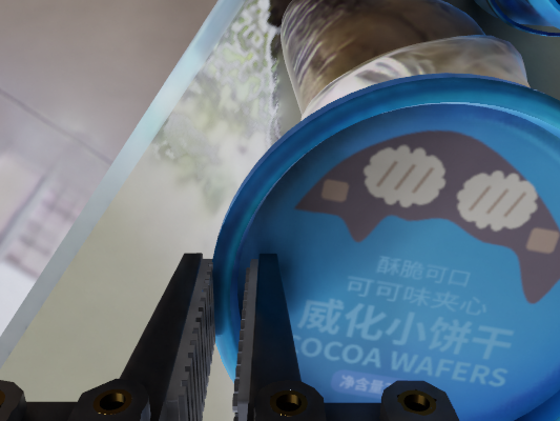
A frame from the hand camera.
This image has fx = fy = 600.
Prompt: Tell me the distance from the viewpoint to point <249, 127>.
A: 46.6 inches
B: 14.5 inches
C: 26.0 inches
Response: B

Prompt: Which is at less depth: point <410, 391> or point <231, 337>?
A: point <410, 391>
B: point <231, 337>
Response: A

Prompt: What's the camera depth reading for point <326, 206>?
A: 5.9 inches
B: 8.9 inches
Response: A

Prompt: i need the depth for point <257, 9>
A: 28.8 inches
B: 13.8 inches
Response: B

Prompt: Let me know the depth of point <465, 201>.
A: 14.5 inches
B: 22.6 inches
C: 5.9 inches
D: 9.3 inches
Response: C

